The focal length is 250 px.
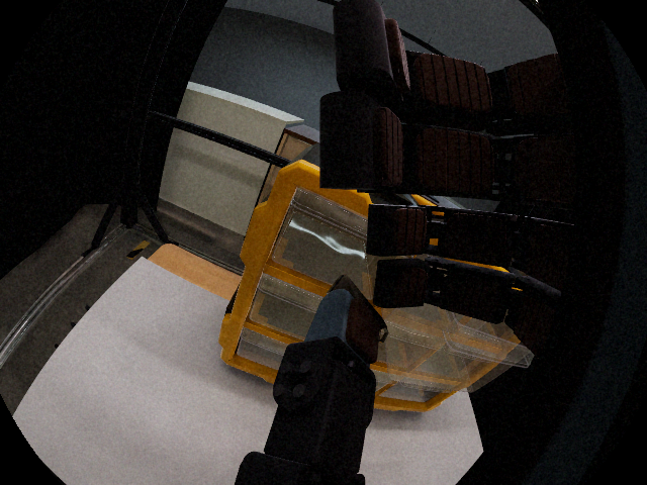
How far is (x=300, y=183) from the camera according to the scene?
18.0 cm

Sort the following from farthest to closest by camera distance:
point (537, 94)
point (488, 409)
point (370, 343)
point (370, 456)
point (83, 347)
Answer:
point (488, 409) > point (370, 456) > point (83, 347) > point (370, 343) > point (537, 94)

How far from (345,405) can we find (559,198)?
7.9 cm

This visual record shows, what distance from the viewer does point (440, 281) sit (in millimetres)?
107

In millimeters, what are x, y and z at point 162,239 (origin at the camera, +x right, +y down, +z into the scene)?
(-901, -14, 1172)

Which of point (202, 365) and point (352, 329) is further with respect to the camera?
point (202, 365)

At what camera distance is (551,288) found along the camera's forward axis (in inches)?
2.59

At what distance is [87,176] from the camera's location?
999mm

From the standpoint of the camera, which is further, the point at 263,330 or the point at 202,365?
the point at 202,365

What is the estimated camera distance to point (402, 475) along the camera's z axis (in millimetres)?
256

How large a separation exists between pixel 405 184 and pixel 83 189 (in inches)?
72.93

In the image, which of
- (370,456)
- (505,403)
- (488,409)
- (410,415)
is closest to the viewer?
(370,456)

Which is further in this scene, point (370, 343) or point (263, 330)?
point (263, 330)

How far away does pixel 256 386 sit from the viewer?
1.045 ft

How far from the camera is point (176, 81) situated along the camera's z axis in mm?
990

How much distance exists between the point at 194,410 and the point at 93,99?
158.7 centimetres

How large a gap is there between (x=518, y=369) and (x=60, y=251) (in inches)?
100.60

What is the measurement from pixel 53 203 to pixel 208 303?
4.392ft

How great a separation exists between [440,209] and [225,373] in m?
0.361

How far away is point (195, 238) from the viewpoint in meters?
1.410

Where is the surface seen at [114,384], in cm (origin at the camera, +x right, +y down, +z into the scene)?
(-28.1, 19.1, 20.5)

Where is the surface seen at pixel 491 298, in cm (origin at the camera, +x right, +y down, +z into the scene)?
(6.9, 2.3, 8.3)

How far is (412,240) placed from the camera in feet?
0.297
